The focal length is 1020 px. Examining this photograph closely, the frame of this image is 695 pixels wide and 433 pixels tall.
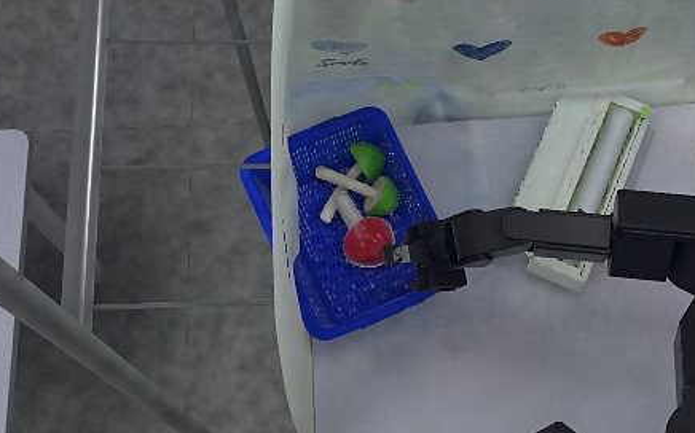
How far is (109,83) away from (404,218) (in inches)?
49.45

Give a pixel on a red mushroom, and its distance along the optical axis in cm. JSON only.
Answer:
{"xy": [359, 245], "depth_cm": 167.7}

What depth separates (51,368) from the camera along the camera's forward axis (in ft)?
8.101

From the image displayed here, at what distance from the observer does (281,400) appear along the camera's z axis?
242.0cm

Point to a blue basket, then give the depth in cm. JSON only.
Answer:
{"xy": [378, 136], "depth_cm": 175.9}

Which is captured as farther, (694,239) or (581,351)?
(581,351)

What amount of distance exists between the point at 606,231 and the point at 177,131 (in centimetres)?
154.4

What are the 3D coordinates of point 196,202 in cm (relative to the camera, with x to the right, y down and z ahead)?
(-38.2, -3.4, 259.8)

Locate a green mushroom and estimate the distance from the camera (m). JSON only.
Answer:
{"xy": [386, 204], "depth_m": 1.720}

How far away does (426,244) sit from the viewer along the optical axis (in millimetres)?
1479

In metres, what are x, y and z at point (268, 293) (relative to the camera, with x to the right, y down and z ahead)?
(-0.193, 0.190, 2.509)

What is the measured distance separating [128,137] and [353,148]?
1095 mm

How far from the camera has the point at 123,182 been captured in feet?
8.612

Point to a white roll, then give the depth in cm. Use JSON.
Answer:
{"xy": [600, 159], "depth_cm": 173.2}

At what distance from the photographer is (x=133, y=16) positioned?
2789mm

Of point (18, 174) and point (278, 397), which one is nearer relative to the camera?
point (18, 174)

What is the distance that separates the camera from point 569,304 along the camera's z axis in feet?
5.619

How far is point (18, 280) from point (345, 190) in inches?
46.88

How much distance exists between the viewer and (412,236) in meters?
1.510

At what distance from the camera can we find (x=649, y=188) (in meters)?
1.777

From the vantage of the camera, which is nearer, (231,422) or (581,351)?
(581,351)
